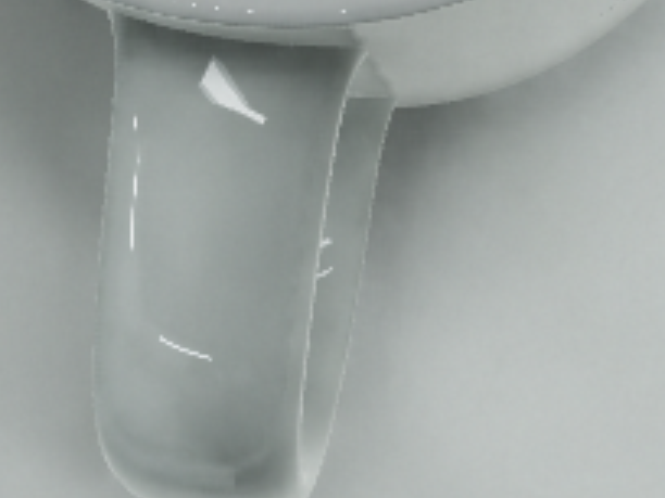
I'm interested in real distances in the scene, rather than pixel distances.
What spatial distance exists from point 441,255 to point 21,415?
0.05 meters

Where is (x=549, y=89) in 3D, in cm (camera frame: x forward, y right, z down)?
(25.3, 2.3, -1.7)

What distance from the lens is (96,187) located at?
258mm

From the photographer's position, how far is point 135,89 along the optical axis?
17.5 cm

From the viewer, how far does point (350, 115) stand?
0.23 metres

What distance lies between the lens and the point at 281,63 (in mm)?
174

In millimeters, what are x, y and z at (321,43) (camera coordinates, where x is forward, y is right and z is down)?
(173, -1, -15)

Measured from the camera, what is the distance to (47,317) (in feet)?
0.85

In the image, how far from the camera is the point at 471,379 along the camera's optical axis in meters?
0.25

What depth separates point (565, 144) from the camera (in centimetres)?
25.3

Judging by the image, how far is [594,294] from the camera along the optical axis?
25.3cm

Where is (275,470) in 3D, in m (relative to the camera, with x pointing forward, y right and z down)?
(0.186, -0.005, 0.018)

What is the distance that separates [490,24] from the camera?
0.592 ft
